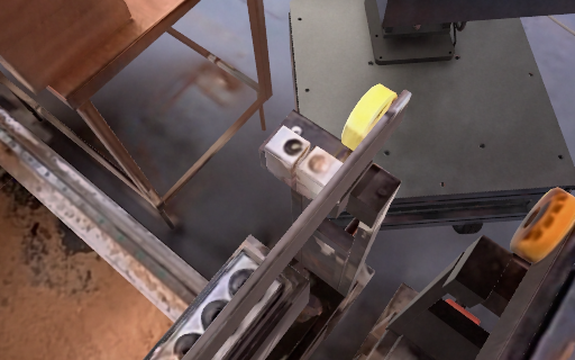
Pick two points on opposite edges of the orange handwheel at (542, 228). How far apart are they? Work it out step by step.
True size ≈ 4.8 cm
Edge pixels: (521, 257), (568, 193)
Size in pixels = sqrt((568 - 521)^2 + (257 - 193)^2) = 79 px
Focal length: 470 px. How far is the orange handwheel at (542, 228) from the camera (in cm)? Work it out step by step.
Distance from the camera = focal length * true size / size in pixels = 470 * 4.8 / 79 = 28.6 cm
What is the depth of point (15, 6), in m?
0.553
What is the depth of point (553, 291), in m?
0.256
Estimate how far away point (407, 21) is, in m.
0.592
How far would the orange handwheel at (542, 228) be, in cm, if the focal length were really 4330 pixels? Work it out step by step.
Distance from the camera = focal length * true size / size in pixels = 4330 * 4.8 / 79 = 263.1 cm
